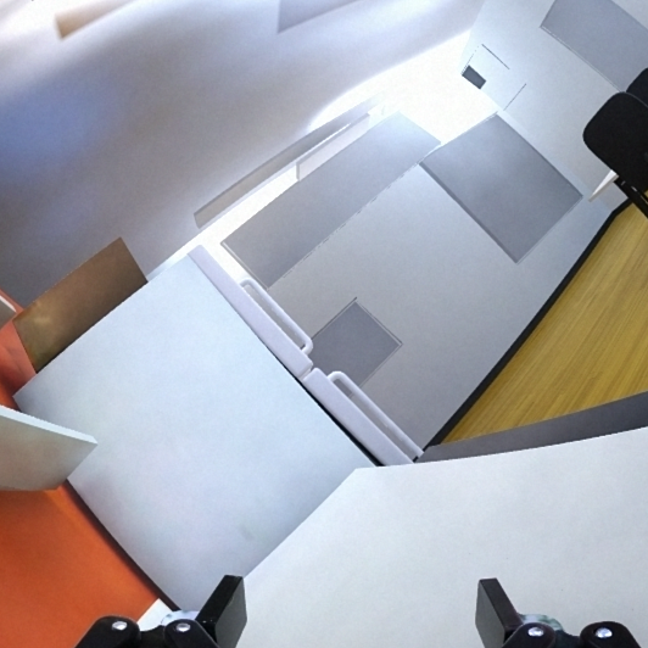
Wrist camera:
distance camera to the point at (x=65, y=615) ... 60 centimetres
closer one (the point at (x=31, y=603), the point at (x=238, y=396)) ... the point at (x=31, y=603)
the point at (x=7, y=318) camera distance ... 107 centimetres
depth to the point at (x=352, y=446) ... 125 centimetres
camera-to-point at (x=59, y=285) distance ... 131 centimetres
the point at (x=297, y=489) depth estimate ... 120 centimetres
